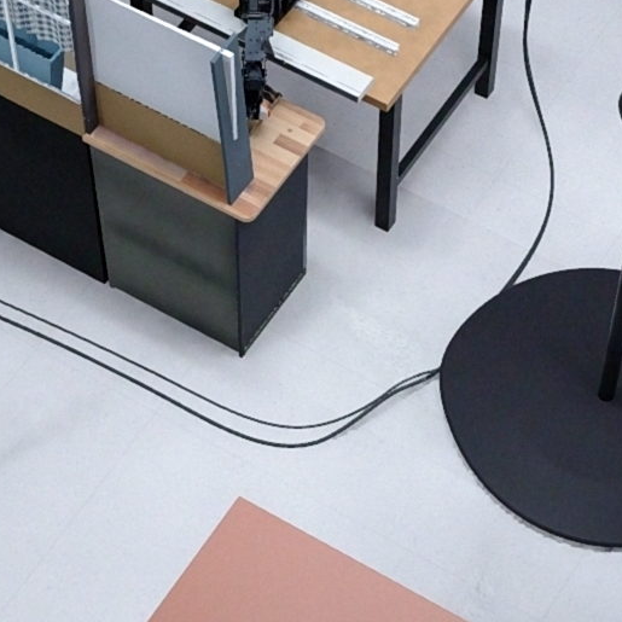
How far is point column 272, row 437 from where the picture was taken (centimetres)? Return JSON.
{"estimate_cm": 466}
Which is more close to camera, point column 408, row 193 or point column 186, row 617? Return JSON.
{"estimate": "point column 186, row 617"}
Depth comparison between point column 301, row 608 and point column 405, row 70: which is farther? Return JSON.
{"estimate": "point column 405, row 70"}
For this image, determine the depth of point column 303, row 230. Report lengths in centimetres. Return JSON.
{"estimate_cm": 474}
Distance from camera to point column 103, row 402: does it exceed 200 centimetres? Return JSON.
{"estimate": true}
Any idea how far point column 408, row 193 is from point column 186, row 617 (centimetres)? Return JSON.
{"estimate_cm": 165}
